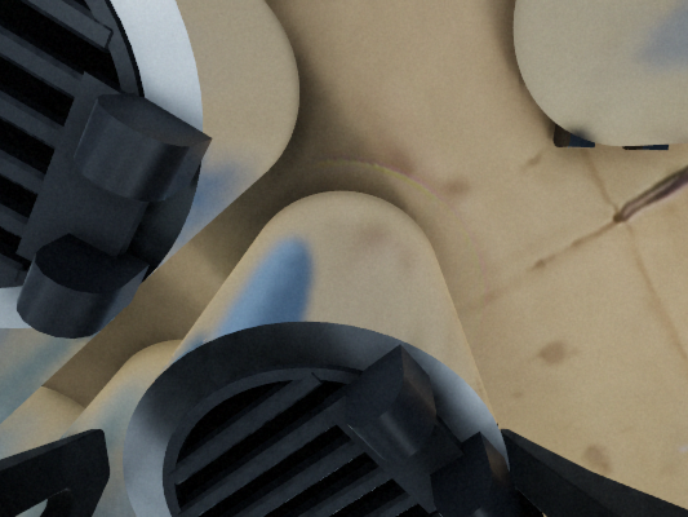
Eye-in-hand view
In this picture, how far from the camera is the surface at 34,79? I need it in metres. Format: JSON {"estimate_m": 0.076}
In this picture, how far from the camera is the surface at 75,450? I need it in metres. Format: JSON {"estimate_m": 0.107}
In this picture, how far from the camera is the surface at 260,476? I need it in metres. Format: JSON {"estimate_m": 0.103}
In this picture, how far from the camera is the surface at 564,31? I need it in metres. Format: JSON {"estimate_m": 0.120}
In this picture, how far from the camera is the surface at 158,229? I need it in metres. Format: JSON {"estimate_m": 0.082}
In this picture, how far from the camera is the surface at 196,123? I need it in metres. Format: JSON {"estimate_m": 0.075}
